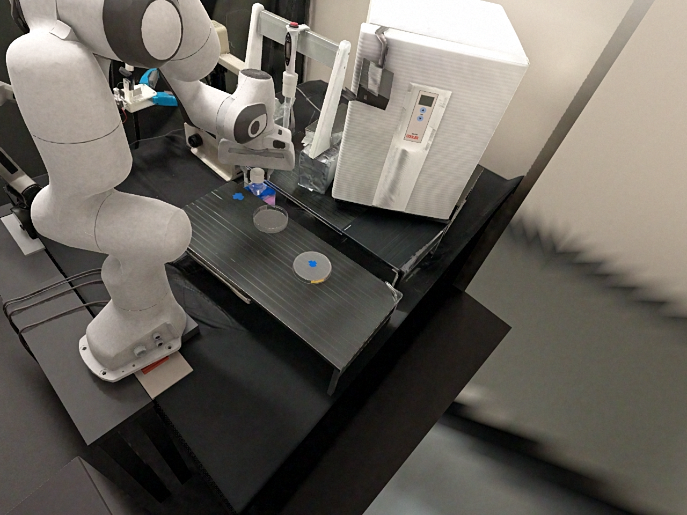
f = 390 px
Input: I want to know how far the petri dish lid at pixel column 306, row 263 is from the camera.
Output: approximately 95.2 centimeters
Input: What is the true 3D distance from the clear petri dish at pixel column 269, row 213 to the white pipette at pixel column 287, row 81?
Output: approximately 33.8 centimeters
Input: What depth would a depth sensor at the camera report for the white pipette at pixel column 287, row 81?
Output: approximately 99.6 centimeters
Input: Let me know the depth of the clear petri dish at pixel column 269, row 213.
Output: approximately 105.7 centimeters
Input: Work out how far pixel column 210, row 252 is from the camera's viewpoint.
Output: approximately 94.1 centimeters
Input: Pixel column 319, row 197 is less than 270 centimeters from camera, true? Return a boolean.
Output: true
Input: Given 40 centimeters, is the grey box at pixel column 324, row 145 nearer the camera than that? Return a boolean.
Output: false
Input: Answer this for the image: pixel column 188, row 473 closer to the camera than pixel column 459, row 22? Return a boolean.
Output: false
